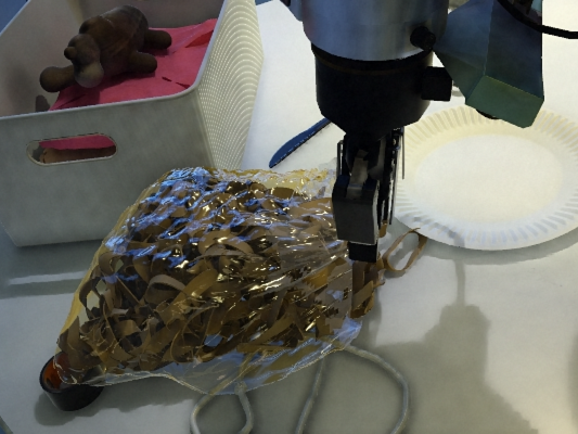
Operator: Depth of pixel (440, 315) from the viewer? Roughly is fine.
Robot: 56 cm
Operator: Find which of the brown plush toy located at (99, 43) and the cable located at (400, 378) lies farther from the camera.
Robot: the brown plush toy
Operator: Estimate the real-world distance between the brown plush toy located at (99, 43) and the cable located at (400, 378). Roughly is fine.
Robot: 49 cm
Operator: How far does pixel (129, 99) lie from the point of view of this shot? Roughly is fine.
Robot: 77 cm
